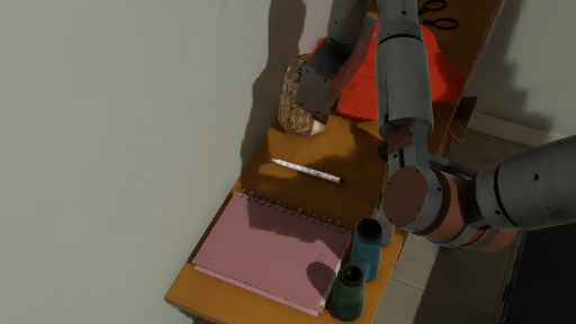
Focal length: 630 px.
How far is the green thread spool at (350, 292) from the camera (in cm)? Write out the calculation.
True span ~ 4.3 cm
Edges: (333, 291), (364, 294)
Span in the image = sqrt((364 - 333)**2 + (294 - 291)**2) = 31 px
Depth = focal length * true span / span in the image = 630 * 4.3 / 31 = 87.4 cm
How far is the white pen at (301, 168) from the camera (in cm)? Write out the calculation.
True span ~ 12.5 cm
Edges: (272, 159), (339, 180)
Span in the image = sqrt((339 - 272)**2 + (180 - 159)**2) = 70 px
Depth = focal length * true span / span in the image = 630 * 12.5 / 70 = 112.5 cm
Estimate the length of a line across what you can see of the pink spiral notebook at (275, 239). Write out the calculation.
True span ~ 15.0 cm
Edges: (255, 292), (288, 207)
Span in the image = sqrt((288 - 255)**2 + (292 - 207)**2) = 91 px
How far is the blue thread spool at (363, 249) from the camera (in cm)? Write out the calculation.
True span ~ 3.9 cm
Edges: (352, 248), (379, 252)
Span in the image = sqrt((379 - 352)**2 + (252 - 248)**2) = 27 px
Depth = focal length * true span / span in the image = 630 * 3.9 / 27 = 91.0 cm
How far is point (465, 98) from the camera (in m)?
1.257
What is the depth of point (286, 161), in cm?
109.1
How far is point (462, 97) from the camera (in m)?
1.260
